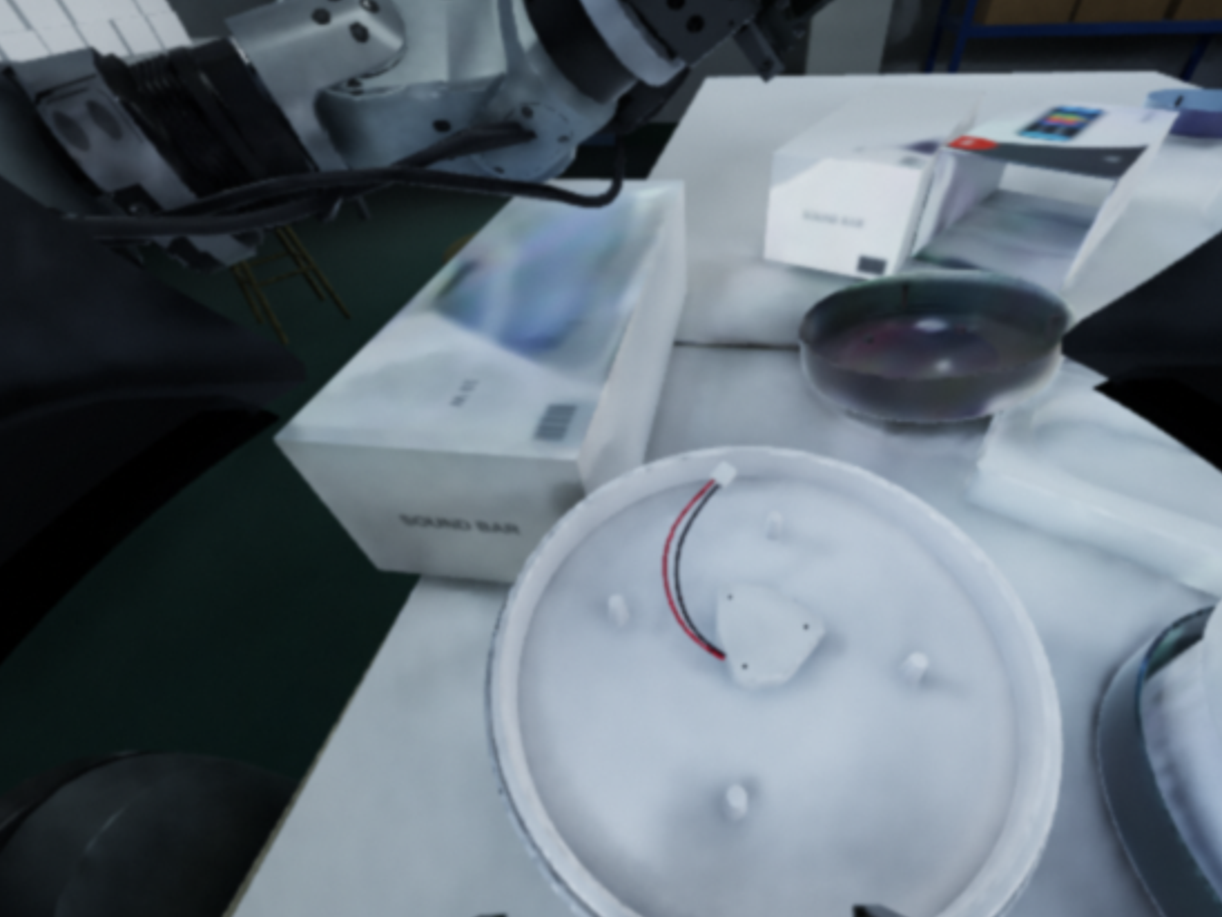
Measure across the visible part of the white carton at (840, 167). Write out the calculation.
Real span ≈ 14.5 cm
Opposite edges: (774, 154), (928, 185)
Span in the image = sqrt((928 - 774)^2 + (185 - 154)^2) = 157 px
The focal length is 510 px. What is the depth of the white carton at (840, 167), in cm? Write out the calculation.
Distance from the camera = focal length * real span / span in the image = 510 * 14.5 / 157 = 47.1 cm
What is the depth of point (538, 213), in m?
0.390
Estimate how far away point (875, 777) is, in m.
0.146
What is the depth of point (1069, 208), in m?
0.615
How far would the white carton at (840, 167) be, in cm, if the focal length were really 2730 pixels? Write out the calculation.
Distance from the camera = focal length * real span / span in the image = 2730 * 14.5 / 157 = 252.1 cm
